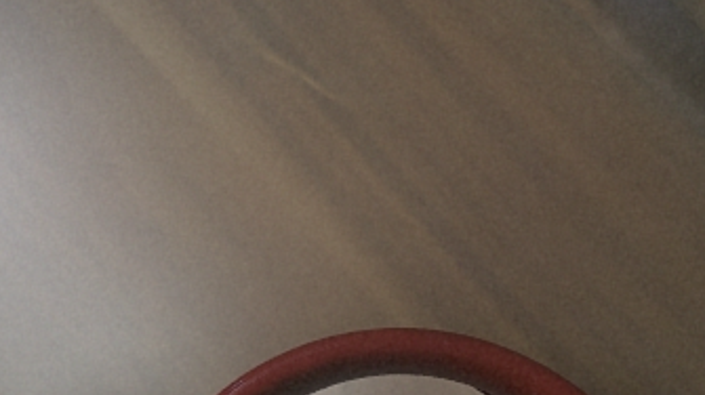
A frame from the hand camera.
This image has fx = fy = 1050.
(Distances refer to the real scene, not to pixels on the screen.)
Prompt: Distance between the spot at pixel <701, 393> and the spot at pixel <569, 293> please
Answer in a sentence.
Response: distance from the spot at pixel <701, 393> to the spot at pixel <569, 293> is roughly 1.5 in

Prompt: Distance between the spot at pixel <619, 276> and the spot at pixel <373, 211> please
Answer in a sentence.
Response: distance from the spot at pixel <619, 276> to the spot at pixel <373, 211> is roughly 2.3 in

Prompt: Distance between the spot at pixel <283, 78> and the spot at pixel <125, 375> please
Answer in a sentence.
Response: distance from the spot at pixel <283, 78> to the spot at pixel <125, 375> is roughly 3.1 in

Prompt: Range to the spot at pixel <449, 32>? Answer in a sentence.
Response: From where the picture was taken, the spot at pixel <449, 32> is about 9.8 in away.

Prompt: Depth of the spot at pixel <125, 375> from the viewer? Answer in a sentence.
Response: The distance between the lens and the spot at pixel <125, 375> is 9.7 in.

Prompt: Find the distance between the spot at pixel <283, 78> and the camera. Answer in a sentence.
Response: The spot at pixel <283, 78> lies at roughly 9.8 in from the camera.

